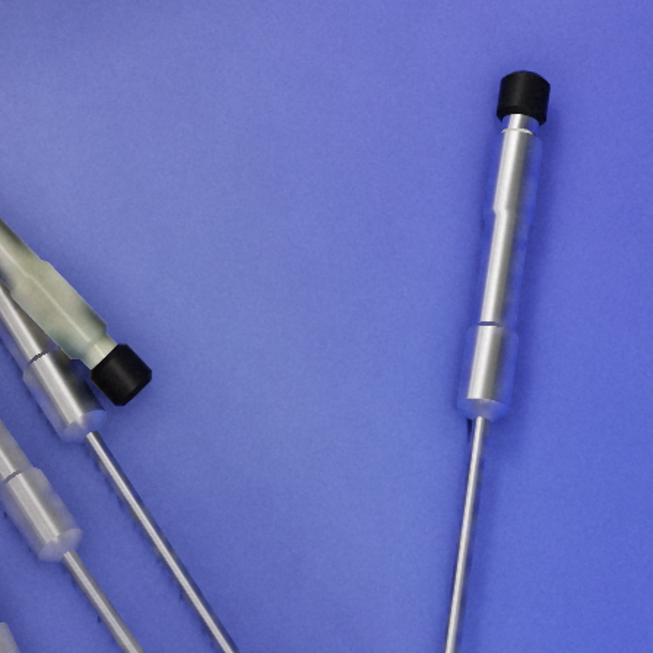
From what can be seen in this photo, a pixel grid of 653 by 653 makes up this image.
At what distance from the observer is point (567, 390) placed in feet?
1.750

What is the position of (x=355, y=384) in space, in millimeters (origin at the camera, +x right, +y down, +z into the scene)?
(3, 7, 536)

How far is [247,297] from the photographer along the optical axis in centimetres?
54.2

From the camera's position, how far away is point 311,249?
544 mm

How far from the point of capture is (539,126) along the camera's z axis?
1.787 ft

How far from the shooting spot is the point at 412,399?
535 mm

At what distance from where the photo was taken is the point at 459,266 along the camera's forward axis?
0.541 metres

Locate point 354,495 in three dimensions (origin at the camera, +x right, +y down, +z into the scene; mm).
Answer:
(3, 19, 531)

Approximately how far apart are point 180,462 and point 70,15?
0.196 feet

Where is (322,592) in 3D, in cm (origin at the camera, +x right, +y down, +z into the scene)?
(0.0, 3.0, 52.7)

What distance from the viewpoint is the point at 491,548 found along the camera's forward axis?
20.73 inches

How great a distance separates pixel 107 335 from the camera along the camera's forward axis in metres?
0.536

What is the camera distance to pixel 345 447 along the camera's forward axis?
53.3 centimetres

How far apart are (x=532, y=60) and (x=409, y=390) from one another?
0.144 feet
